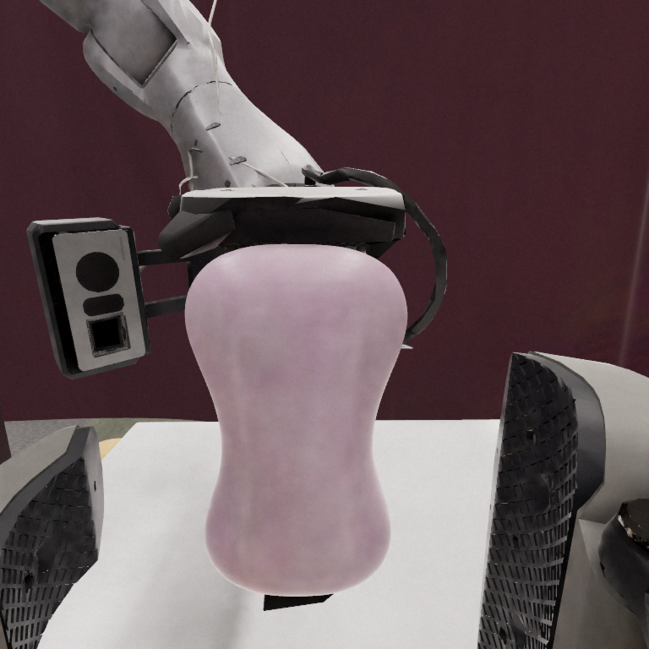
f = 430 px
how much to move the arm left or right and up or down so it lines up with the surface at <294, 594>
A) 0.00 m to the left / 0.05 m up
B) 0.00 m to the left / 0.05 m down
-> B
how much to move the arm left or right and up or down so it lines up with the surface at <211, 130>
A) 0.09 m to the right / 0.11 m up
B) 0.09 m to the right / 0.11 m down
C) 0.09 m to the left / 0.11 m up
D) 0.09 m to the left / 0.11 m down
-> C
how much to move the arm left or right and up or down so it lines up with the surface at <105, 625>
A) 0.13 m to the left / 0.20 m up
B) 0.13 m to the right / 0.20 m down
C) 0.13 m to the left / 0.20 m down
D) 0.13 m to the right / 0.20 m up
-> C
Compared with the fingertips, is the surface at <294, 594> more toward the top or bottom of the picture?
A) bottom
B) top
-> A
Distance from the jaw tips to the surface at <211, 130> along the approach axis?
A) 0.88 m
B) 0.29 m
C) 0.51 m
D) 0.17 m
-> B
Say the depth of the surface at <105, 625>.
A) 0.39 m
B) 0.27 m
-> B
